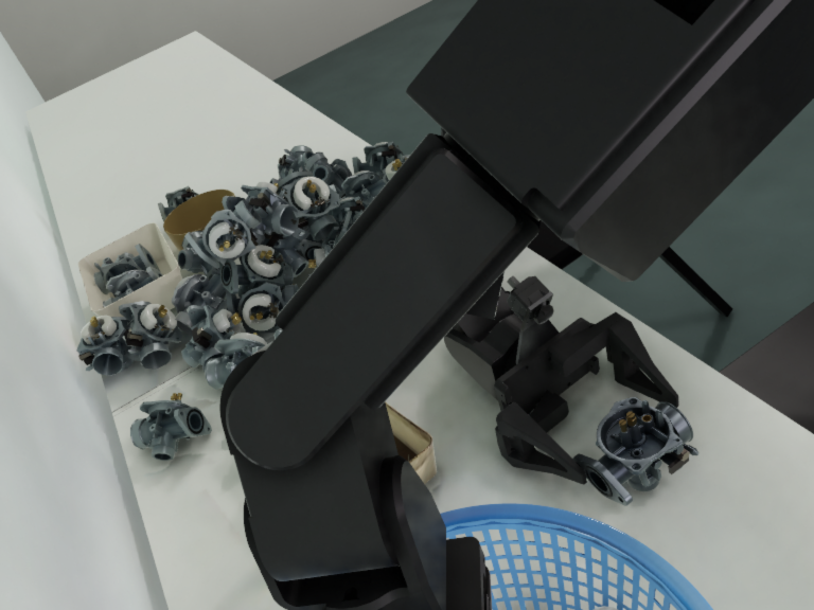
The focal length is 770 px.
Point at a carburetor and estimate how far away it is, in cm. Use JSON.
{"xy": [183, 419], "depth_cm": 77.4}
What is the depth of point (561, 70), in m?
0.264
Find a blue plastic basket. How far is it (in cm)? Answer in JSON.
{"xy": [683, 588], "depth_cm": 42.9}
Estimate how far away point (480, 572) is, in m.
0.405
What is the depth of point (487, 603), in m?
0.415
